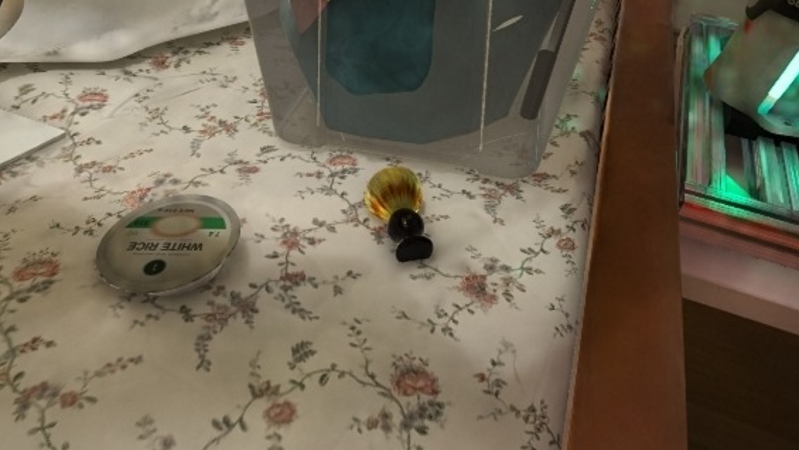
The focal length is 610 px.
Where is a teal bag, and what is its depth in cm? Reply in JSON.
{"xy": [400, 2], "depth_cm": 59.3}
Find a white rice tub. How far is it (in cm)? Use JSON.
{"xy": [195, 231], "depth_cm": 54.8}
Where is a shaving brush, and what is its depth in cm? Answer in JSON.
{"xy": [383, 200], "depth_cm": 61.5}
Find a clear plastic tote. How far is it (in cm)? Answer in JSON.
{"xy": [501, 45], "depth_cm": 58.6}
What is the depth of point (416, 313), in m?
0.530
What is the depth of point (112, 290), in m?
0.527
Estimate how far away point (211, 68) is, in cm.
87.4
